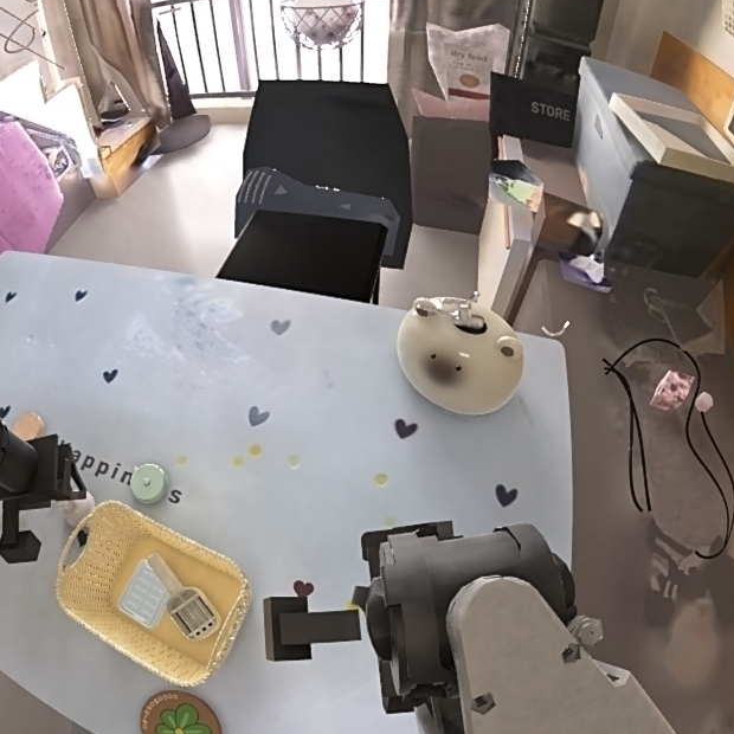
> distance from camera to the yellow woven basket at pixel (188, 572)?
(A) 201.6cm (B) 21.3cm (C) 95.4cm (D) 45.1cm
D
> Looking at this photo, what's the depth of the translucent plastic case at pixel (147, 594)?
(A) 19.6cm (B) 88.6cm (C) 9.2cm (D) 41.7cm
D
> Give me the range from the camera to the cream bear-face tissue holder at pixel (448, 336).
(A) 35.0cm (B) 51.5cm (C) 75.8cm
B
> In this image, is point (379, 252) over 170cm away from the camera?
(A) No (B) Yes
A
> What is the range offset of point (116, 618) behind the brown round coaster at pixel (197, 729)?
(A) 17.7cm (B) 5.8cm (C) 10.1cm
B
> Given 50cm, is point (113, 643) nearer the camera than that?
(A) Yes (B) No
A
> Depth difference? point (197, 725) vs. point (512, 553).
(A) 12.7cm (B) 32.8cm (C) 7.9cm (D) 20.4cm
D
> Quick check: how far is point (462, 400) from the cream bear-face tissue holder at pixel (448, 336)?
(A) 8.3cm (B) 1.3cm (C) 4.4cm (D) 2.4cm
A
